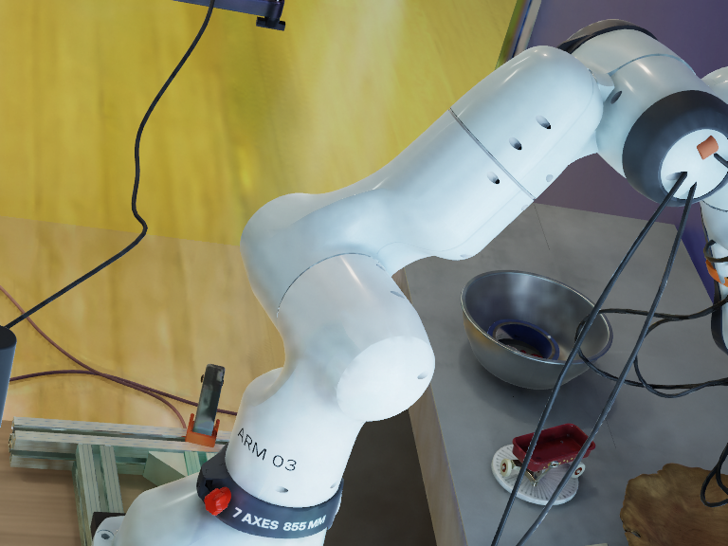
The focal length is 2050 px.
How much further from the camera does pixel (495, 397) appear to be than pixel (69, 431) in m? Format: JSON -> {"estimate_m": 0.35}
Pixel (483, 146) vs pixel (530, 482): is the first one farther from the camera? Format: JSON -> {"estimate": false}
ok so pixel (69, 445) and pixel (391, 268), which one is further away from the camera in this shot
Format: JSON -> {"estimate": "pixel (69, 445)"}
Are the camera and pixel (77, 441) separated by more than 5 m? Format: JSON -> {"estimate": false}
